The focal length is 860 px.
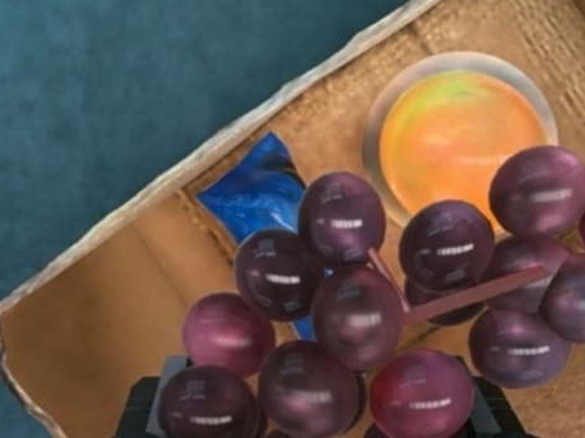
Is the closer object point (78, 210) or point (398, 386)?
point (398, 386)

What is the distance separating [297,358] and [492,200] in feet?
0.166

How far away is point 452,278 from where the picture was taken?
6.84 inches

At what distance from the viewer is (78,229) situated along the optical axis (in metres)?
0.406

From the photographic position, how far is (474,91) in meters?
0.335

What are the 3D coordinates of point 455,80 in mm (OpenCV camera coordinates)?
(66, -56, 348)

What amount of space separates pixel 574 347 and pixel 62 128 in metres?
0.242

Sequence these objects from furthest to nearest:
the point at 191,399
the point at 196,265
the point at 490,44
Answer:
the point at 196,265 > the point at 490,44 > the point at 191,399

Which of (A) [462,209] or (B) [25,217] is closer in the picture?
(A) [462,209]

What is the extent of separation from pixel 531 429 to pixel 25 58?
0.269 meters

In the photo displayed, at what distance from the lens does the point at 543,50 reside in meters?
0.374

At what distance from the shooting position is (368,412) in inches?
14.58

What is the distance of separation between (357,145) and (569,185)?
22.2 centimetres

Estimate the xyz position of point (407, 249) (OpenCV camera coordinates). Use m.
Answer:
(0.023, 0.006, 0.176)

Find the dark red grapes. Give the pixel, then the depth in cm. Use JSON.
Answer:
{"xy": [574, 297], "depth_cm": 16.8}

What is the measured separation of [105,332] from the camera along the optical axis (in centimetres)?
31.3

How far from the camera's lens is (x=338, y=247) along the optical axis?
0.552 feet

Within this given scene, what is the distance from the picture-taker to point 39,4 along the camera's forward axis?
38.5 cm
